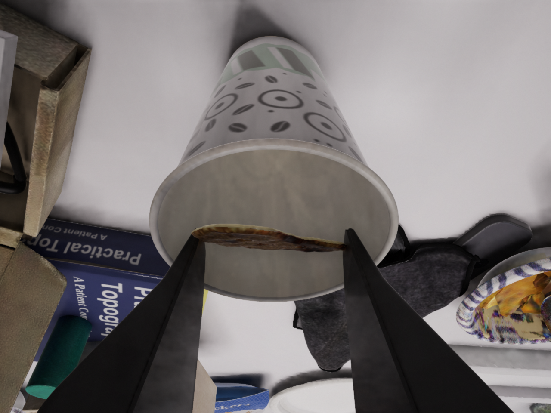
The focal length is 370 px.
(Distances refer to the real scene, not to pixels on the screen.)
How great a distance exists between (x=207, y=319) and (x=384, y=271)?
20.6cm

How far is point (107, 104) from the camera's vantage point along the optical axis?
8.86 inches

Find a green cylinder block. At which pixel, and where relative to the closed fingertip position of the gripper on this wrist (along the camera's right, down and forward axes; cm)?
(45, 373), offset (-17.6, 11.5, 14.5)

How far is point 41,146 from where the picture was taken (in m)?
0.190

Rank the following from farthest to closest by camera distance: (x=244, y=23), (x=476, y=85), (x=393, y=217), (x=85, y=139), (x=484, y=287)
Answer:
(x=484, y=287)
(x=85, y=139)
(x=476, y=85)
(x=244, y=23)
(x=393, y=217)

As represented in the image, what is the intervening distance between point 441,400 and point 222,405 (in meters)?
0.497

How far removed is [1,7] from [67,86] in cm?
5.1

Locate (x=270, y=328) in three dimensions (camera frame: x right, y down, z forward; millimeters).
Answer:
(-5, 142, 428)

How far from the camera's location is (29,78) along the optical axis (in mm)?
210

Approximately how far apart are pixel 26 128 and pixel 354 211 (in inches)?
8.31

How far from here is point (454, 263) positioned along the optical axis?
0.314 meters

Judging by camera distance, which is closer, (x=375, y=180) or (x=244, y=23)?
(x=375, y=180)

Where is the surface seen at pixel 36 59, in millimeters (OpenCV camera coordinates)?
(-111, -69, 172)

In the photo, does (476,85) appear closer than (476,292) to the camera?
Yes

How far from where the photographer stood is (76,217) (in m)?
0.296

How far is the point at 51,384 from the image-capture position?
28.1 centimetres

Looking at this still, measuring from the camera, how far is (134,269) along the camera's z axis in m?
0.282

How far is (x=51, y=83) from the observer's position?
17.9 cm
